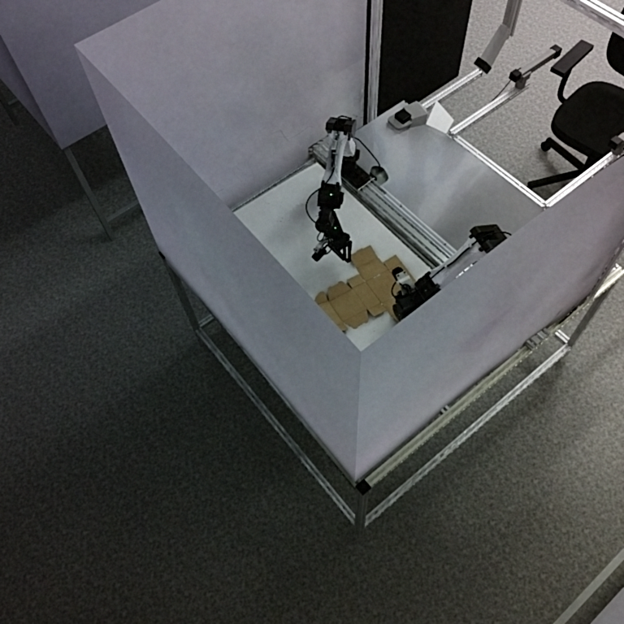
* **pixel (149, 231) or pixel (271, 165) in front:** pixel (271, 165)
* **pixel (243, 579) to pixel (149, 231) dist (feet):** 6.1
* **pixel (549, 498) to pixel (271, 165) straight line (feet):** 5.9
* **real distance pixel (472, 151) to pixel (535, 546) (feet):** 5.3
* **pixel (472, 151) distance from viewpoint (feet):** 8.6
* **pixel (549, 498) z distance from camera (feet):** 8.8
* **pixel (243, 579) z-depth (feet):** 8.4
